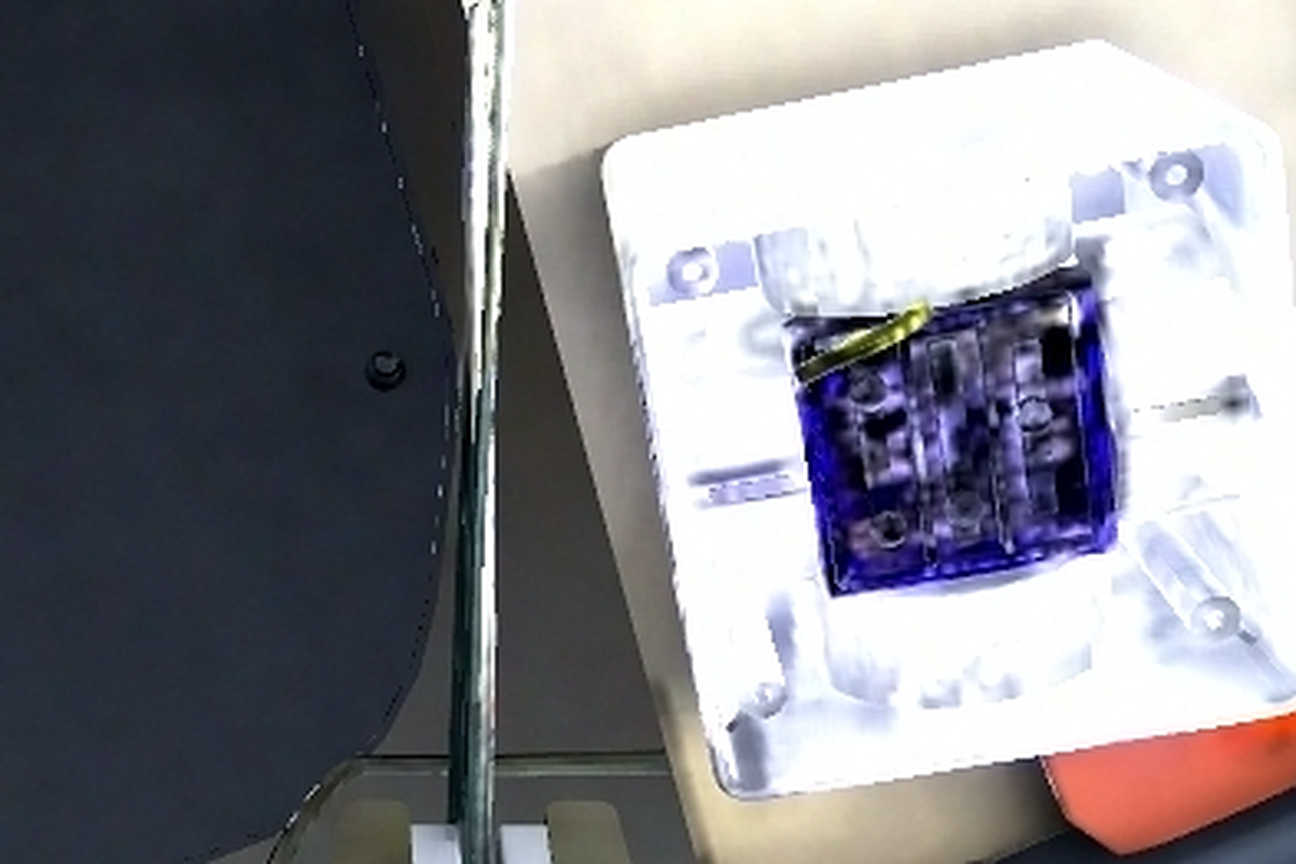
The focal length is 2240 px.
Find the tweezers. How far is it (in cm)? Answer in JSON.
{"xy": [473, 829], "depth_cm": 13.6}
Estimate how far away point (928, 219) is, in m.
0.277
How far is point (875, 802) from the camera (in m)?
0.375
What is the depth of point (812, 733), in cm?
30.3
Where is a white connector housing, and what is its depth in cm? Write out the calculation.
Location: (1073, 341)
Edge pixels: (927, 76), (1040, 755)
Size in pixels = sqrt((1040 - 927)**2 + (755 - 76)**2) = 688 px
Real size ~ 9.5 cm
Distance = focal length * real size / size in pixels = 2240 * 9.5 / 688 = 30.9 cm
